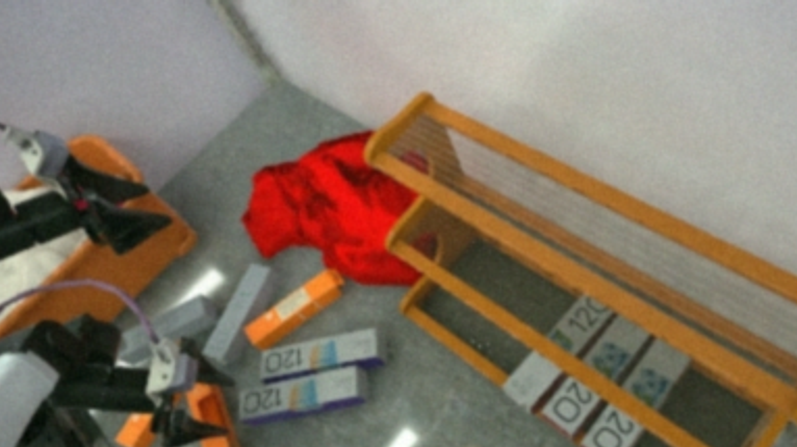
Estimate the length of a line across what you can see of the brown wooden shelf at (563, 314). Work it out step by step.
Real size ~ 49.3 cm
Opposite edges: (389, 231), (786, 421)
Size in pixels = sqrt((786 - 389)**2 + (421 - 231)**2) = 440 px
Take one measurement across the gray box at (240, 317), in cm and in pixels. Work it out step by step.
Real size ~ 17.0 cm
Opposite edges: (217, 361), (268, 268)
Size in pixels = sqrt((268 - 217)**2 + (361 - 268)**2) = 106 px
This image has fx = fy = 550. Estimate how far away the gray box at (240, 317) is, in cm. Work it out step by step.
Distance from the camera = focal length * real size / size in pixels = 550 * 17.0 / 106 = 88.2 cm
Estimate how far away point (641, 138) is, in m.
0.53
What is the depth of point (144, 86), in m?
1.04
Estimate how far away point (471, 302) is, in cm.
65.1
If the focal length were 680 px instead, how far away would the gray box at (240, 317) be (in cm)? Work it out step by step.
Distance from the camera = focal length * real size / size in pixels = 680 * 17.0 / 106 = 109.1 cm
